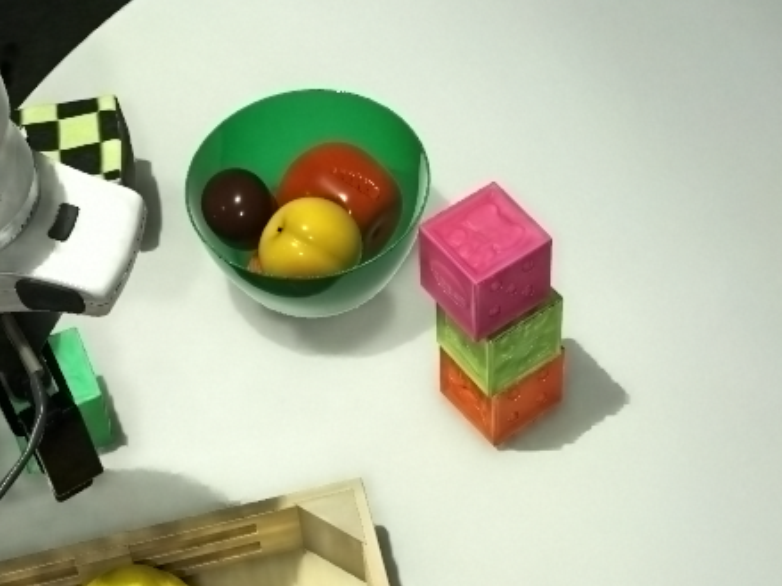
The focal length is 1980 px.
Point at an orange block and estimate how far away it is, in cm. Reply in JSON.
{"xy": [469, 399], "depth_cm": 119.4}
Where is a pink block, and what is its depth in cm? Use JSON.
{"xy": [487, 287], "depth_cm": 109.1}
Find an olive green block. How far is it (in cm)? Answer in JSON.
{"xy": [503, 357], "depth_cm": 113.8}
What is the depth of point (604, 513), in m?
1.169
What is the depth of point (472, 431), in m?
1.207
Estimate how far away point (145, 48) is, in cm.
141.9
